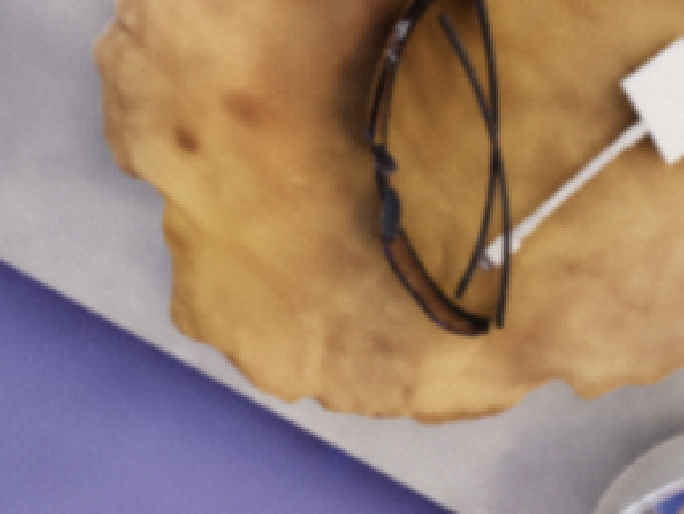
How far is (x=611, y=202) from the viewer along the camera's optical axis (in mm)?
224

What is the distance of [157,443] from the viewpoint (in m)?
0.314

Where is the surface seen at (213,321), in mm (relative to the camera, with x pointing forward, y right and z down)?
(259, -47, 30)

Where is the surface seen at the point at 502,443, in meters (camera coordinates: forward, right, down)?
(0.298, 0.094, 0.108)

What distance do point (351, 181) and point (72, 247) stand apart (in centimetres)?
14.8

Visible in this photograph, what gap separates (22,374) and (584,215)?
0.905 feet

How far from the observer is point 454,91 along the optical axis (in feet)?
0.747

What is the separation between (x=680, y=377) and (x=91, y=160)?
299 mm

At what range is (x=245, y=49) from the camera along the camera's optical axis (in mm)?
222

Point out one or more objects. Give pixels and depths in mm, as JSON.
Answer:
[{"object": "dark sunglasses", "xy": [409, 271], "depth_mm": 231}]

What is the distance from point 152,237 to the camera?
0.999 feet

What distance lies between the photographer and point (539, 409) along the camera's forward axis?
28.3cm

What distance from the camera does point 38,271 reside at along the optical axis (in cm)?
32.9

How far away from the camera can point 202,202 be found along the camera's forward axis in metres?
0.242
